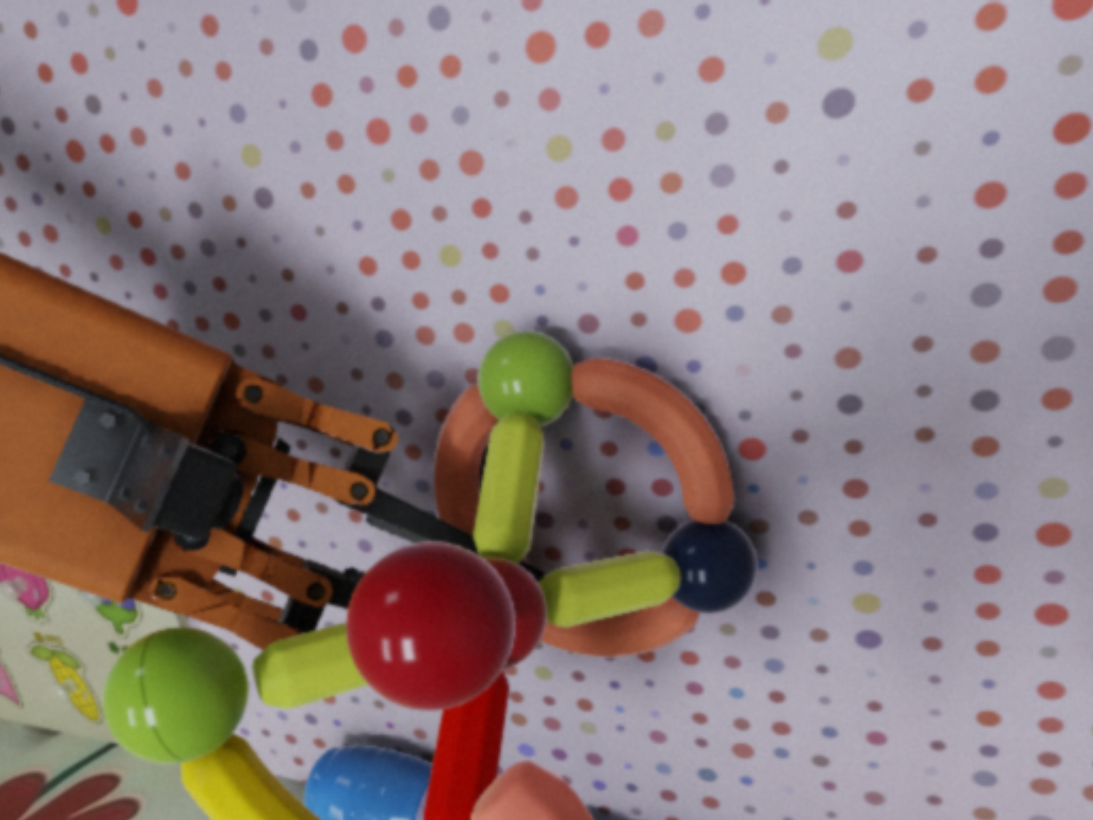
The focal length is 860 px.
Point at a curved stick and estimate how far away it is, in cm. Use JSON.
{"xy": [695, 463], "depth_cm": 29.5}
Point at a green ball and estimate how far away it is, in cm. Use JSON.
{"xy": [188, 699], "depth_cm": 20.9}
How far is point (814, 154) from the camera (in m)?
0.259
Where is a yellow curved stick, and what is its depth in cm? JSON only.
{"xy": [237, 780], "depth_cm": 22.7}
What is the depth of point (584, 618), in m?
0.277
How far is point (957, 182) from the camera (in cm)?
24.8
